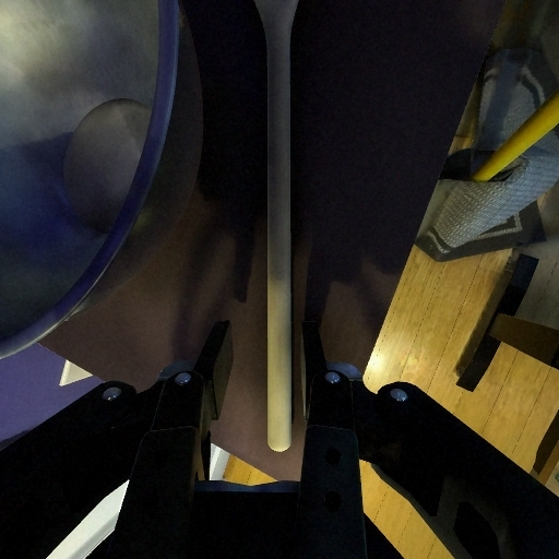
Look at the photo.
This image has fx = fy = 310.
point (360,250)/point (117,18) closer to jaws = point (360,250)
offset to point (24,107), gripper frame = left by 146 millimeters; up by 106 millimeters; forward by 88 millimeters
